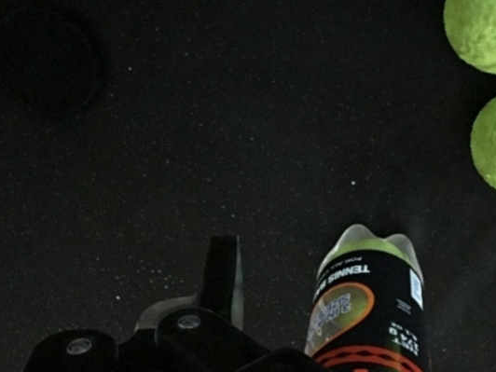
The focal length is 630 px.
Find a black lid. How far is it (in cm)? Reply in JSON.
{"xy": [63, 48], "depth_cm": 43.6}
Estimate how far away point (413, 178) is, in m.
0.447
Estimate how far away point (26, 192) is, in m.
0.504
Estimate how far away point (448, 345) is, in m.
0.505
